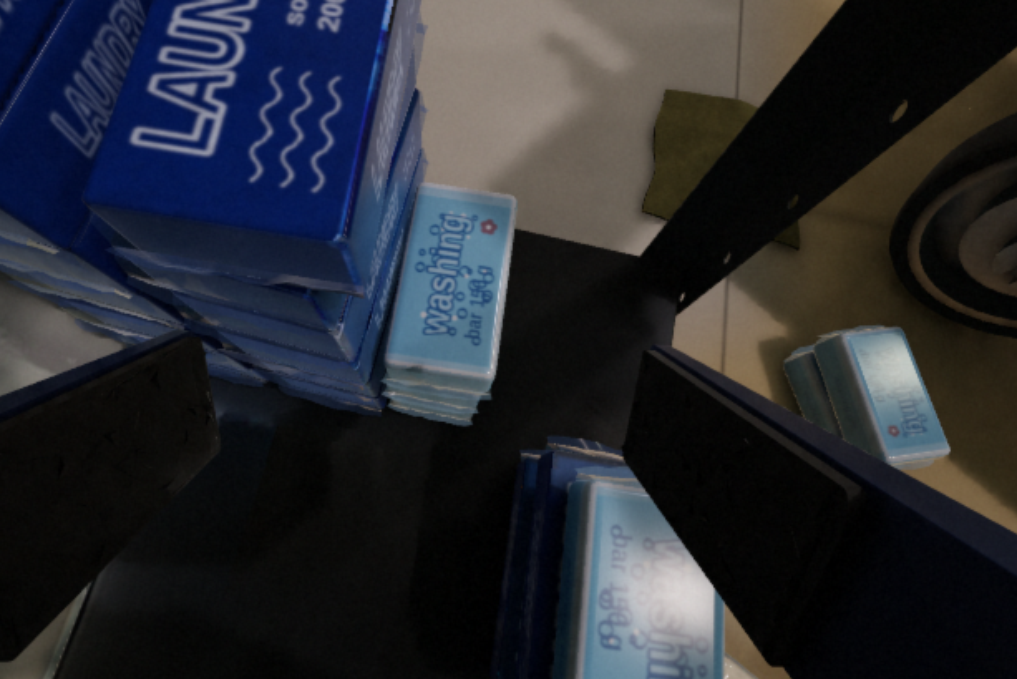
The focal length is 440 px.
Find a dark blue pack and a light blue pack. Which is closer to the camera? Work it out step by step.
Dark blue pack: pixel (262, 7), depth ≈ 11.4 cm
Light blue pack: pixel (440, 261), depth ≈ 20.5 cm
Compare the depths: 11.4 < 20.5
Closer to the camera: dark blue pack
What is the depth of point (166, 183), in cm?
10.1
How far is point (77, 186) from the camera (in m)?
0.125
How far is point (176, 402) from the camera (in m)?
0.079
